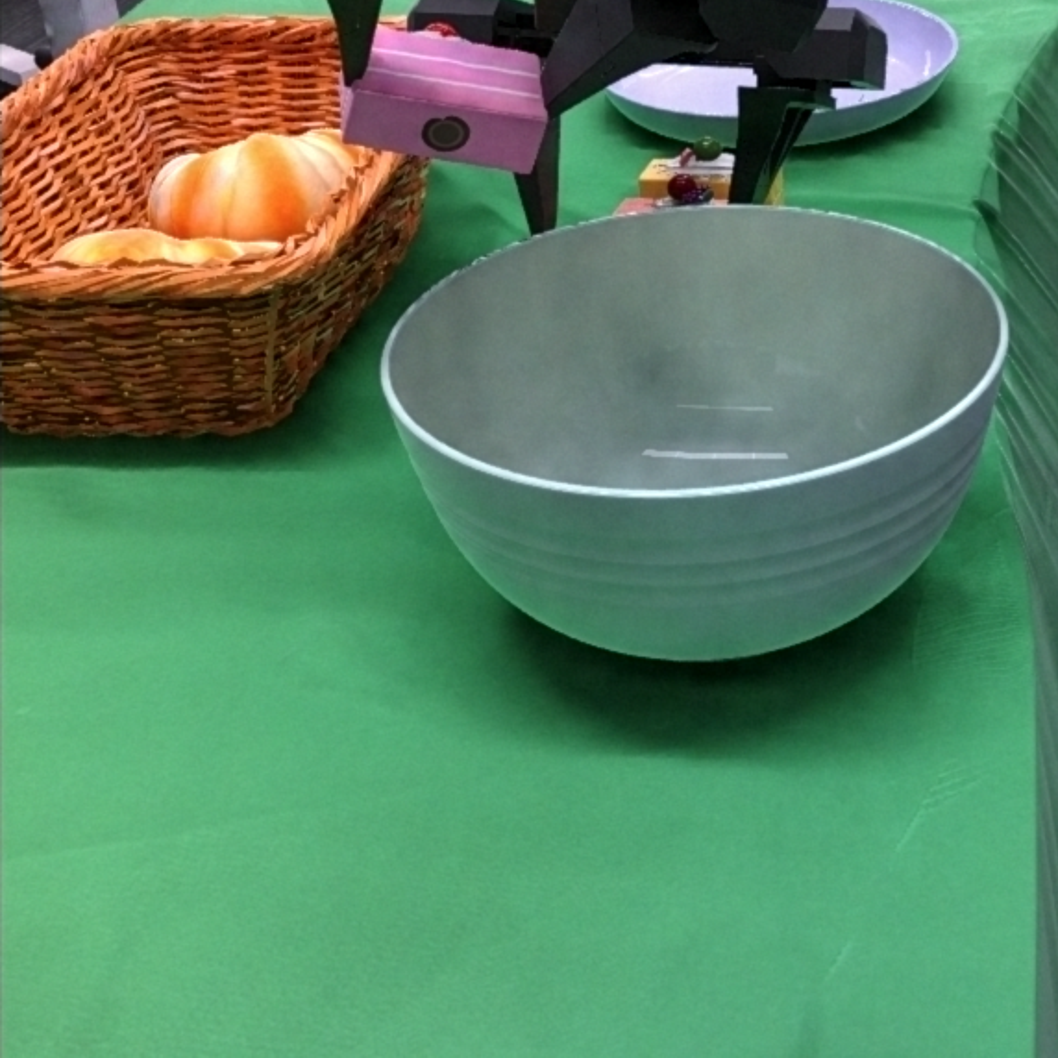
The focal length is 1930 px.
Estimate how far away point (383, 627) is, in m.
0.653
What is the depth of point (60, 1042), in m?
0.508
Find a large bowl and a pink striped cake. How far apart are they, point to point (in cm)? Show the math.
Large bowl: pixel (761, 494), depth ~ 53.1 cm
Pink striped cake: pixel (446, 76), depth ~ 61.8 cm
Gap in the image plane ~ 16.7 cm
Depth gap = 61.8 - 53.1 = 8.7 cm
Total distance = sqrt(gap in the image plane**2 + depth gap**2) = sqrt(16.7**2 + 8.7**2) = 18.8 cm
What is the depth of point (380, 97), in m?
0.604
